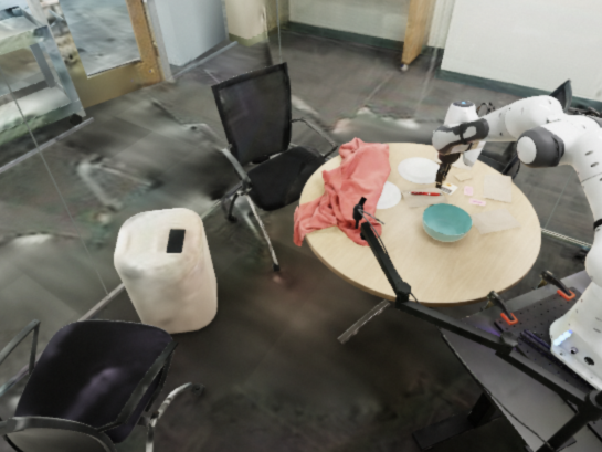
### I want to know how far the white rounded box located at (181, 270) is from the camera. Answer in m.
1.80

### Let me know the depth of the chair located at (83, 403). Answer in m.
1.40

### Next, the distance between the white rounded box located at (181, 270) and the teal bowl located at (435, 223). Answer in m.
1.06

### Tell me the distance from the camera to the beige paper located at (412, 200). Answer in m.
1.73

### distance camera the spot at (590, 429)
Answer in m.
1.04

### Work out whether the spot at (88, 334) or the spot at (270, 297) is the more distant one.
spot at (270, 297)

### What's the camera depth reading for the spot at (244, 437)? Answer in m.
1.77

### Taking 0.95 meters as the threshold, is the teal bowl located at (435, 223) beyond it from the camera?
yep

